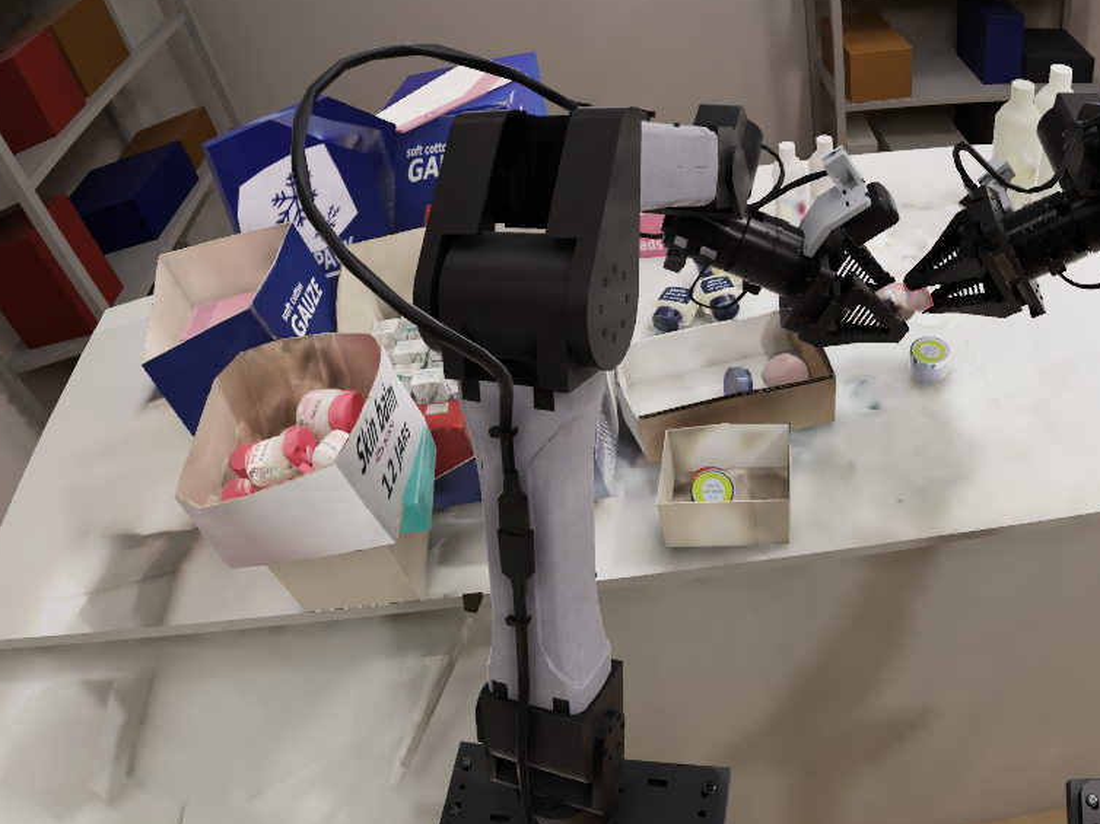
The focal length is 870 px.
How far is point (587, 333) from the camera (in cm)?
36.7
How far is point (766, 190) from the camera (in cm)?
104.9
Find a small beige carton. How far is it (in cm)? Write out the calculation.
Location: (738, 452)
Opposite edges: (724, 424), (724, 545)
Apparent span = 545 − 424 = 121 px
Physical span ≈ 10.4 cm
Distance = focal length × physical span ÷ apparent span = 870 × 10.4 ÷ 121 = 74.8 cm
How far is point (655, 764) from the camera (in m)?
0.604
